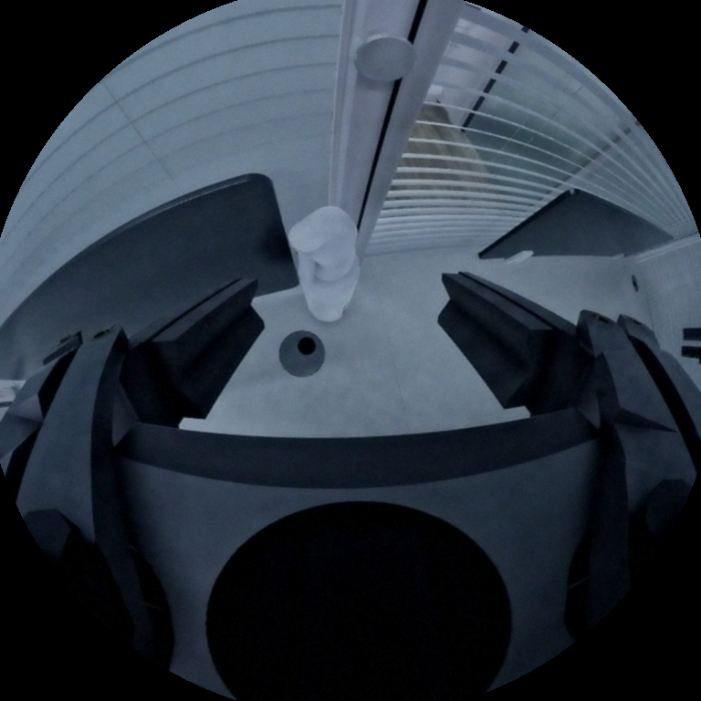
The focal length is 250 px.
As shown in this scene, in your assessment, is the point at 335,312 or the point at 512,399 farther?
the point at 335,312

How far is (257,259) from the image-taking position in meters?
0.246

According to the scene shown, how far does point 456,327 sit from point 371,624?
0.087 metres

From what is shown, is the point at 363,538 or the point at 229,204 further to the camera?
the point at 229,204

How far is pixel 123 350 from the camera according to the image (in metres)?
0.033

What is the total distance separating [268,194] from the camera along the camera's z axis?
5.98 inches

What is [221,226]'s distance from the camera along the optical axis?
170mm

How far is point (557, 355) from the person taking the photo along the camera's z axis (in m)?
0.042

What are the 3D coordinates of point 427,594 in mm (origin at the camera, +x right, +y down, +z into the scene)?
(6, 18, 12)

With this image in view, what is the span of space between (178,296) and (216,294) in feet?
0.861

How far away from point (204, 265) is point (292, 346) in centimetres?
18.7

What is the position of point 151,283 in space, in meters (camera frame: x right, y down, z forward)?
(-0.214, -0.072, 0.208)

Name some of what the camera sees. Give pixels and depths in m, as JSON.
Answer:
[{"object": "dark grey desk divider", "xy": [571, 216], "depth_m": 0.223}]

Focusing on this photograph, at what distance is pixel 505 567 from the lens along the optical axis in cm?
0.9

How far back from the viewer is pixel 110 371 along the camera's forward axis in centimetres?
2.4

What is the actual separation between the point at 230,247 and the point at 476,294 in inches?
8.62

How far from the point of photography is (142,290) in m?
0.213

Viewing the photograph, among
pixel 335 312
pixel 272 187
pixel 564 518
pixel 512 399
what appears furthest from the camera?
pixel 335 312
